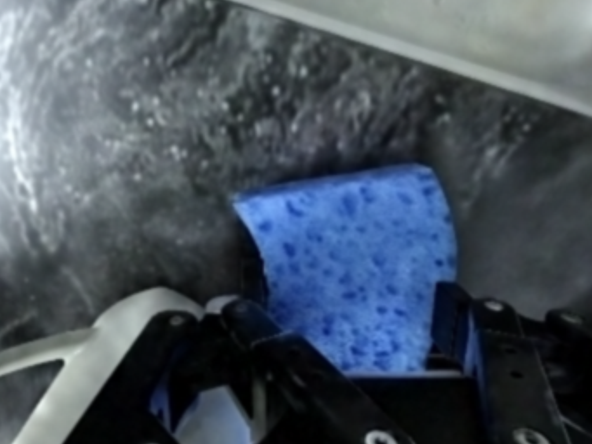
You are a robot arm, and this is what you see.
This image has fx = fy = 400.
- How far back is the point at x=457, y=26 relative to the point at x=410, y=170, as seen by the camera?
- approximately 124 mm
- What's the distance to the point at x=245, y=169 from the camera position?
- approximately 151 mm
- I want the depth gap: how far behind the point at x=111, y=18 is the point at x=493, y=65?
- approximately 144 mm
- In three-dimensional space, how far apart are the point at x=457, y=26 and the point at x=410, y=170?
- approximately 174 mm
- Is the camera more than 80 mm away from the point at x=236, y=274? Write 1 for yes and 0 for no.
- 1
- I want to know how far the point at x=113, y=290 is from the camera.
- approximately 176 mm
